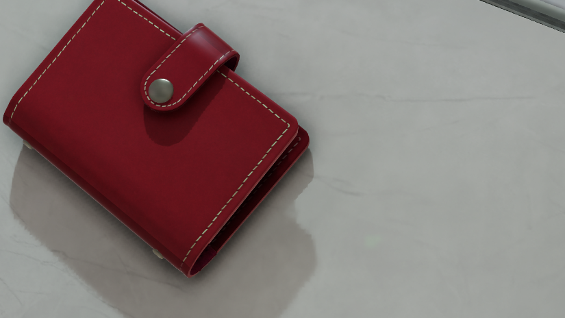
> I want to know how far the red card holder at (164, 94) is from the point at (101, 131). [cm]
3.0
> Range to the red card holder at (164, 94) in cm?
36.1
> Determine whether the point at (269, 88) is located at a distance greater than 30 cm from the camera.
yes
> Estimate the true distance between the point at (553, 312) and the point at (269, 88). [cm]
13.9
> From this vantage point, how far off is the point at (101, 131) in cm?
36.7
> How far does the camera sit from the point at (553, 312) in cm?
34.3
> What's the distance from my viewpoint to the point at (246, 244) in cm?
36.7
